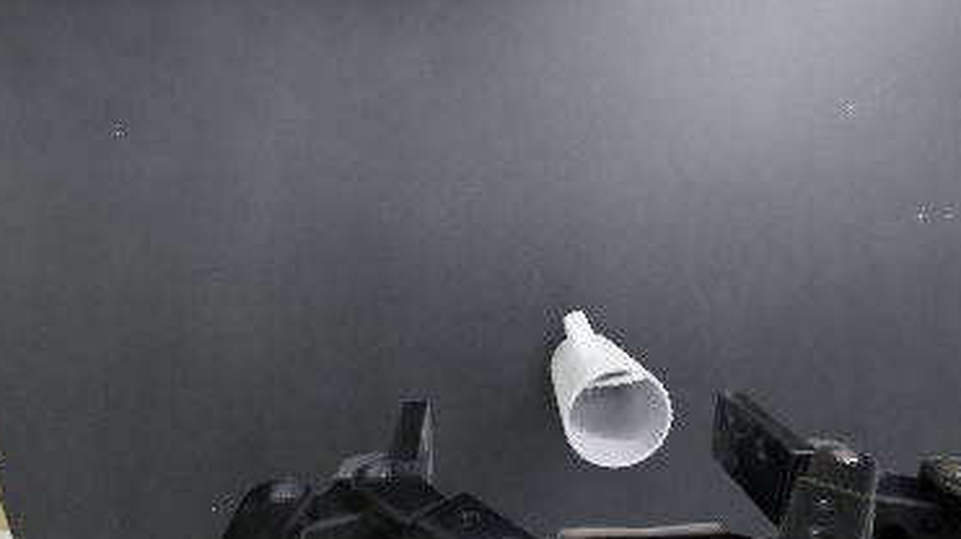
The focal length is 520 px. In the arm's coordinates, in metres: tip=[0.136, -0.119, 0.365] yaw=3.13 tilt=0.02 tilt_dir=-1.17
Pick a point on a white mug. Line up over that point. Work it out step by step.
White mug: at (630, 436)
Spot straight below the gripper: (503, 256)
Offset right in the image ≈ 0.102 m
Offset up in the image ≈ -0.144 m
Image right, in the arm's axes = (cos(yaw), sin(yaw)) = (cos(3.13), sin(3.13)) = (-1.000, 0.012)
Image up, in the arm's axes = (-sin(yaw), cos(yaw)) = (-0.012, -1.000)
Move = offset right × image right + offset up × image up = 0.102 × (-1.000, 0.012) + (-0.144) × (-0.012, -1.000) = (-0.100, 0.145) m
New position = tip + move = (0.136, -0.119) + (-0.100, 0.145) = (0.036, 0.026) m
Length of the move = √((-0.100)² + 0.145²) = 0.176 m
Lined up before moving (within 0.02 m)? 0.176 ≥ 0.02, so no
